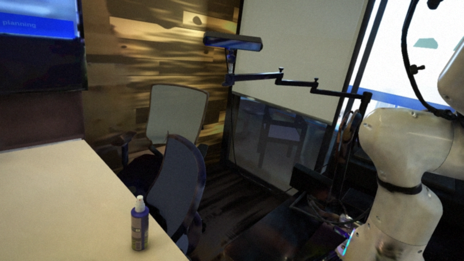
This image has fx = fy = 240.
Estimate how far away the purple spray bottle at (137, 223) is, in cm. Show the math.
Real span ~ 4.9 cm
Endpoints: (131, 223), (148, 223)
Span in the image = 148 - 131 = 17 px
Distance = focal length * real span / span in the image = 240 * 4.9 / 17 = 69.2 cm
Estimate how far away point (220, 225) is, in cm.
195.6
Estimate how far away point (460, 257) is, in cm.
70.8
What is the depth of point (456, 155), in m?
0.402
